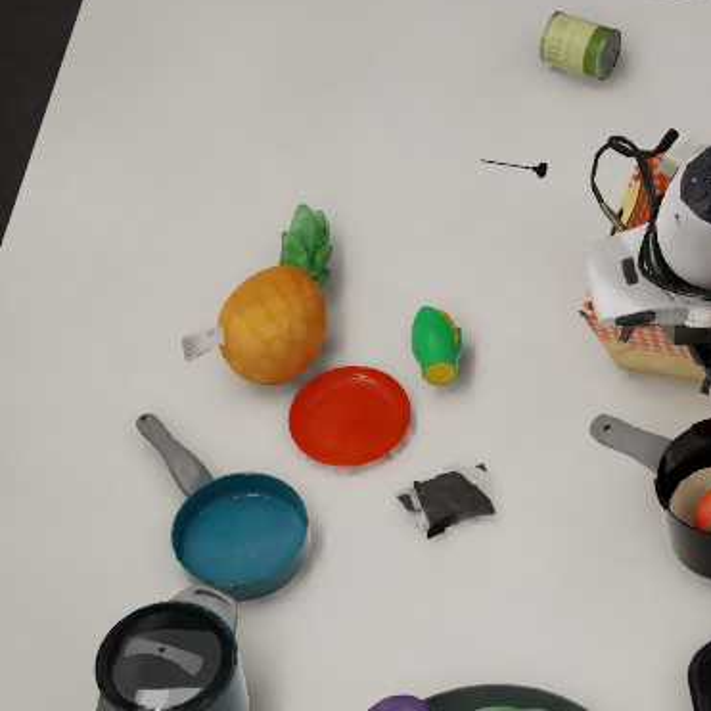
I'm curious how long the green can is.
Answer: 0.07 metres
To grasp the green can, what opening width is needed?
Answer: 0.05 metres
depth of the green can
Answer: 3.79 metres
Does a 0.067 metres opening suffice to grasp the red plate at (342, 432) across its width? Return a boolean.
Answer: false
